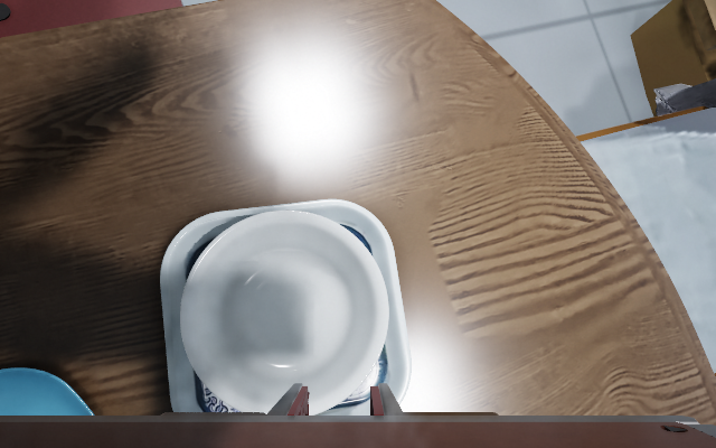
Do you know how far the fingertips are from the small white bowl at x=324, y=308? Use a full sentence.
The Euclidean distance from the gripper fingertips to the small white bowl is 151 mm.
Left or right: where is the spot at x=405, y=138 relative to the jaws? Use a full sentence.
To line up with the spot at x=405, y=138, the gripper must shift right.
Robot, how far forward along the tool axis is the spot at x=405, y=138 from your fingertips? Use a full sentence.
The approach depth from the fingertips to the spot at x=405, y=138 is about 177 mm.
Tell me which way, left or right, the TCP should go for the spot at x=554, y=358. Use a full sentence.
Relative to the end effector, the spot at x=554, y=358 falls on the right.
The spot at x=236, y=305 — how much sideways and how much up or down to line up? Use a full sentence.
In its own frame, the gripper should go toward the spot at x=236, y=305 by 72 mm to the left and 34 mm up.
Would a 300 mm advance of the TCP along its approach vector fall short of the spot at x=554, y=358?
nope
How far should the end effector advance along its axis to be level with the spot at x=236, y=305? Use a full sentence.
The axial distance from the jaws to the spot at x=236, y=305 is 138 mm.
